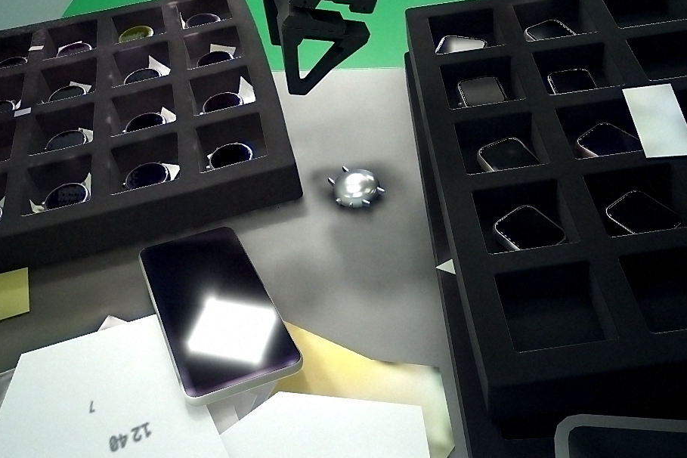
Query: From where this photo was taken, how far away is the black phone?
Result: 0.581 m
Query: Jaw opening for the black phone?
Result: 0.081 m
